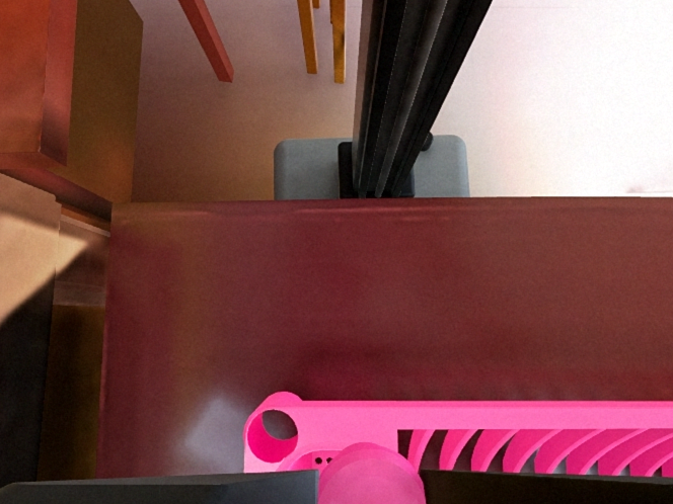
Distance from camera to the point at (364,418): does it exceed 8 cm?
yes
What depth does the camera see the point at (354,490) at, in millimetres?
It's 78 mm away.
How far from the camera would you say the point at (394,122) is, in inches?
The camera is 18.4 in from the point at (394,122).
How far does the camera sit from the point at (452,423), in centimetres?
I'd estimate 15.3 cm.
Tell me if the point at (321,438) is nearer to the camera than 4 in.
no
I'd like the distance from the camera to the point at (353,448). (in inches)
Maybe 3.4 in.
